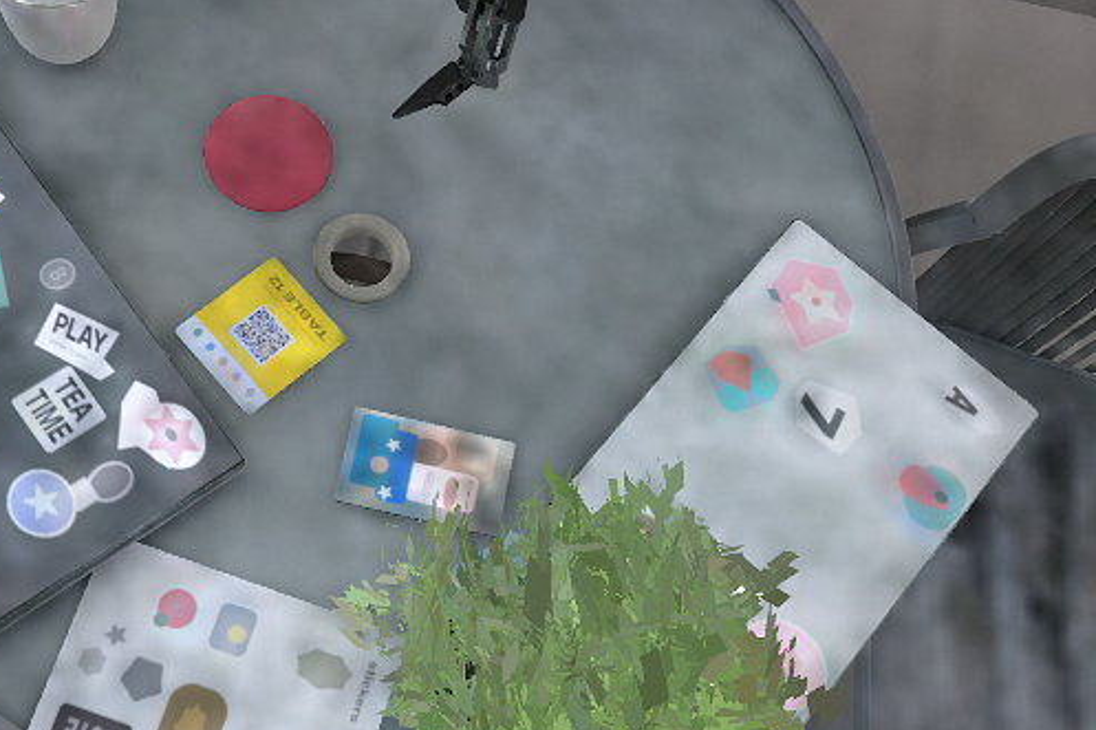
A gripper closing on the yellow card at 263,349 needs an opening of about 89 millimeters.
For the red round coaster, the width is 92 millimeters.
